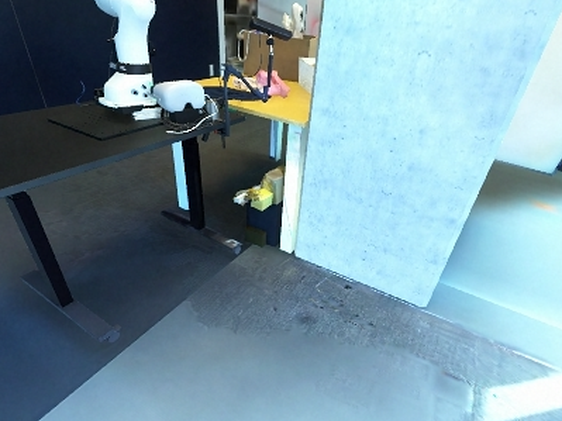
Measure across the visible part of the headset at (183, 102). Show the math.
Physical span ~ 18.1 cm
Endpoints: (157, 102), (205, 102)
Span in pixels = 205 - 157 = 48 px
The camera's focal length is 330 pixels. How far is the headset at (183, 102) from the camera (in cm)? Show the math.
Distance from the camera = focal length * physical span / span in pixels = 330 * 18.1 / 48 = 124.4 cm
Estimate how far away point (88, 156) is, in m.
1.037
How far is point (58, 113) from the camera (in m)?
1.337
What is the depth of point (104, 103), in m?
1.276
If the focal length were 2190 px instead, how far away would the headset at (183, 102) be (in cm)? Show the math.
Distance from the camera = focal length * physical span / span in pixels = 2190 * 18.1 / 48 = 825.8 cm
